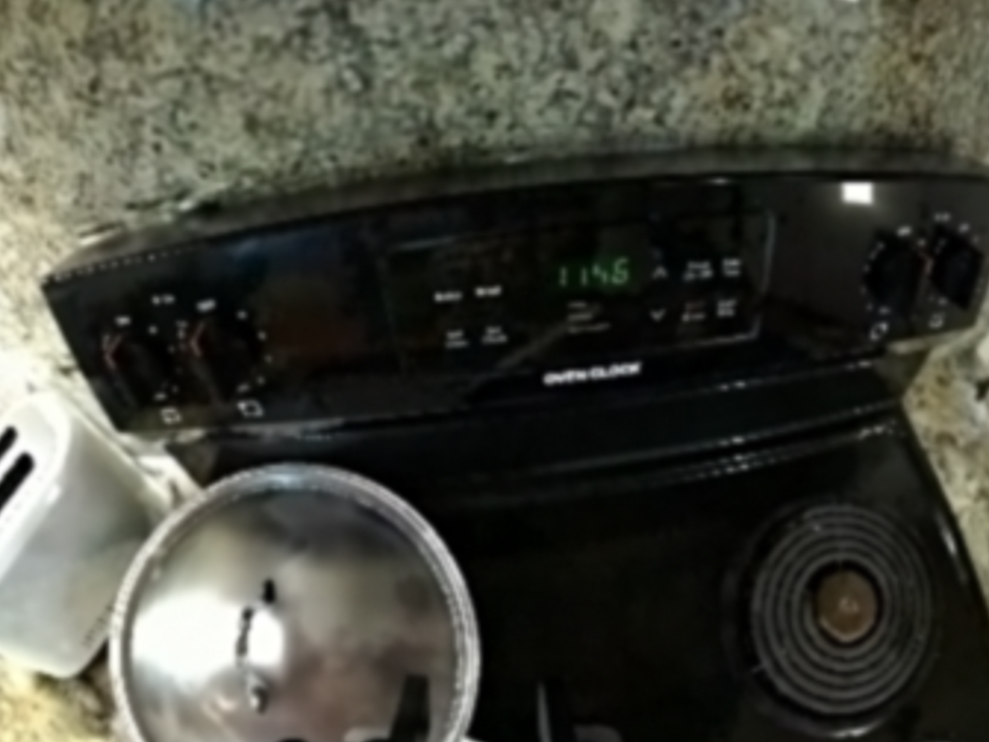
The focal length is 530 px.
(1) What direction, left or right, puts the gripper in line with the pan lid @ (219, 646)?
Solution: Left.
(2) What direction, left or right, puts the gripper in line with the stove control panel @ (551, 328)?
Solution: Right.
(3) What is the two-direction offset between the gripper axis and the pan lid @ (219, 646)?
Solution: 20.2 cm left and 10.2 cm down.
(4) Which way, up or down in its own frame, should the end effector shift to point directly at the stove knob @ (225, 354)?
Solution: Up.
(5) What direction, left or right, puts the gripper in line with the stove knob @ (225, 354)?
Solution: Left.
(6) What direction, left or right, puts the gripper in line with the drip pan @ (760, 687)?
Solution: Right.
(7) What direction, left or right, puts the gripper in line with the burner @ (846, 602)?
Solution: Right.
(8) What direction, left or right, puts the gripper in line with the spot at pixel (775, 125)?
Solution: Right.
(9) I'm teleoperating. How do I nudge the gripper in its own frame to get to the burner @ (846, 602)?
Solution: 30.0 cm right, 9.1 cm down and 20.1 cm forward.
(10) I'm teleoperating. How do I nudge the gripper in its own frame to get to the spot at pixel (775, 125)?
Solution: 20.0 cm right, 27.6 cm up and 14.7 cm forward.
